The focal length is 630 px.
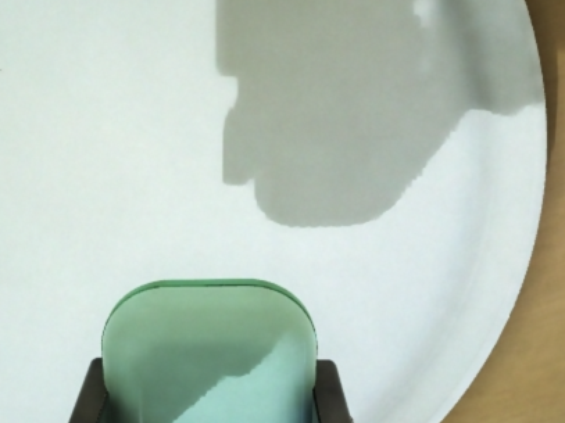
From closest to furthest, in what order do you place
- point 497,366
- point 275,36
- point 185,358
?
point 185,358 → point 275,36 → point 497,366

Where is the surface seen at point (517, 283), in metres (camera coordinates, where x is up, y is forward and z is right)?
(-0.022, 0.198, 0.070)

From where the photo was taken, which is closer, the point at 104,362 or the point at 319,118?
the point at 104,362

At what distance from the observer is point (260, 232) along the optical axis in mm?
200

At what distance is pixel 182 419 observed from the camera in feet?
0.410

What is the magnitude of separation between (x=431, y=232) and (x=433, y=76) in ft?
0.159

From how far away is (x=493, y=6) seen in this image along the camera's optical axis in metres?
0.180

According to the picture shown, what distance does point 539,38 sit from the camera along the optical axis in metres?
0.199

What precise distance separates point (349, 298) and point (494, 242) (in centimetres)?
4.8

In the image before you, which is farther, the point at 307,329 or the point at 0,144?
the point at 0,144

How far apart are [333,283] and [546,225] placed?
0.072 metres

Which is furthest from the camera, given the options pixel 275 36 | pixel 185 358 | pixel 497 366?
pixel 497 366

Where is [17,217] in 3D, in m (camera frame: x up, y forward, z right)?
(-0.002, 0.192, -0.083)

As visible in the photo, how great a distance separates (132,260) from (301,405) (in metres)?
0.090

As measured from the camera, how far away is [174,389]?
0.123 meters

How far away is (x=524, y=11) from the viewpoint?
0.176 meters

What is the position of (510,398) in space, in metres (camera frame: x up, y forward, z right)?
(-0.067, 0.233, 0.080)

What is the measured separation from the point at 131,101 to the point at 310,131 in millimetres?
55

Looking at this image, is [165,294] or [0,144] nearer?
[165,294]

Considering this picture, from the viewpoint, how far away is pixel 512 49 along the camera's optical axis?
0.182 m

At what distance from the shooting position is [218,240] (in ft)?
0.655

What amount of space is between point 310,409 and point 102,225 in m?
0.096

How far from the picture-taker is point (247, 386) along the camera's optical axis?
0.124m
